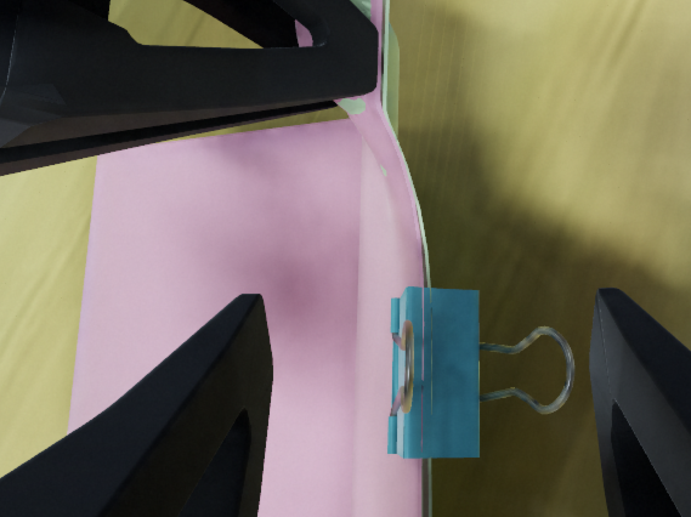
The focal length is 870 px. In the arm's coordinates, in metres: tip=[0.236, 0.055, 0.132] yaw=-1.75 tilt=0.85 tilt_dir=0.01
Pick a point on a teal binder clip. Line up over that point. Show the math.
Teal binder clip: at (448, 354)
Spot straight below the gripper: (497, 351)
Offset right in the picture ≈ -0.009 m
Offset up in the picture ≈ -0.001 m
Picture right, in the arm's axes = (cos(yaw), sin(yaw)) = (cos(-1.75), sin(-1.75)) = (-0.178, -0.984)
Picture up, in the arm's axes = (-sin(yaw), cos(yaw)) = (0.984, -0.178)
Move = offset right × picture right + offset up × picture up = -0.009 × (-0.178, -0.984) + (-0.001) × (0.984, -0.178) = (0.001, 0.009) m
Target = tip + move = (0.236, 0.055) + (0.001, 0.009) = (0.237, 0.064) m
Length of the move = √(0.001² + 0.009²) = 0.009 m
Lined up before moving (within 0.02 m)? 0.009 < 0.02, so yes
